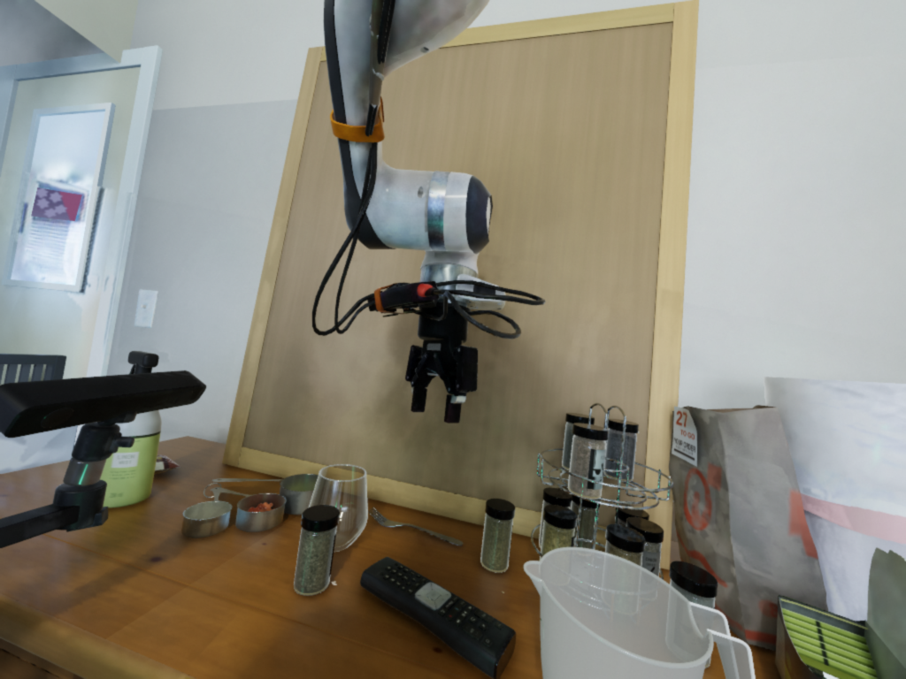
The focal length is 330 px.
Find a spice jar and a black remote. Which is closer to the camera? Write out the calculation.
Spice jar: at (584, 456), depth ≈ 43.5 cm
Black remote: at (419, 592), depth ≈ 39.0 cm
Compare the depths: 39.0 < 43.5
Closer to the camera: black remote
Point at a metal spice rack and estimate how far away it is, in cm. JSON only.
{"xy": [617, 514], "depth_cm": 46.4}
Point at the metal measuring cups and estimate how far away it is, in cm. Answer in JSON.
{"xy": [217, 513], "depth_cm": 54.0}
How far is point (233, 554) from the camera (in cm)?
45.9
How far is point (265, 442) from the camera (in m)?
0.746
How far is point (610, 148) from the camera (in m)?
0.669
